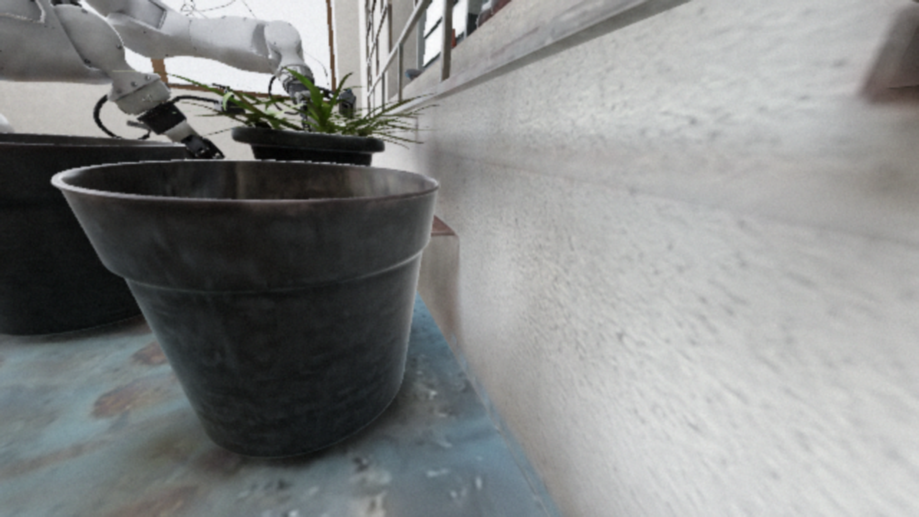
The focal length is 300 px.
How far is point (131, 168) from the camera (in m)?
0.15
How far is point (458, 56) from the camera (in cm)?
48.1
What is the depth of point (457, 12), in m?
0.94
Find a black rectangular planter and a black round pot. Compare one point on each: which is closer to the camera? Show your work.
Black rectangular planter: pixel (259, 140), depth ≈ 35.9 cm
Black round pot: pixel (332, 270), depth ≈ 11.5 cm
Compare the depths: 11.5 < 35.9
Closer: black round pot
